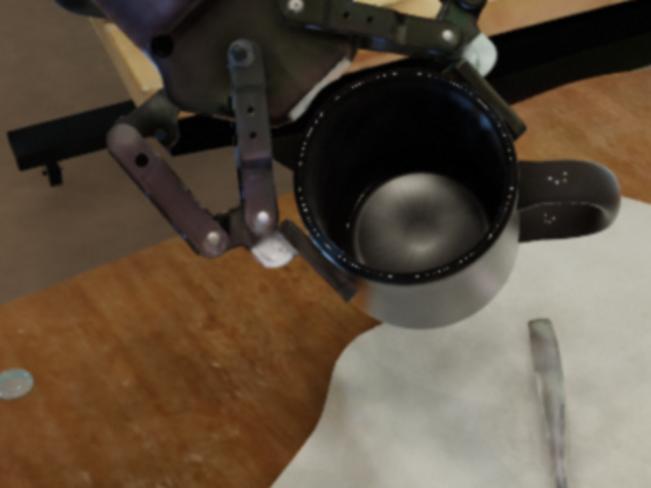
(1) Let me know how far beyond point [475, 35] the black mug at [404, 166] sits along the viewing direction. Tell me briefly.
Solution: 8.6 cm more distance.
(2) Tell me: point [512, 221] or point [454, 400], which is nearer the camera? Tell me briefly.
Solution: Looks like point [512, 221].
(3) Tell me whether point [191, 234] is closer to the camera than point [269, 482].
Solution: Yes.
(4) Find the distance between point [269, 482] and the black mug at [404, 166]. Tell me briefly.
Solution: Around 15.0 cm.
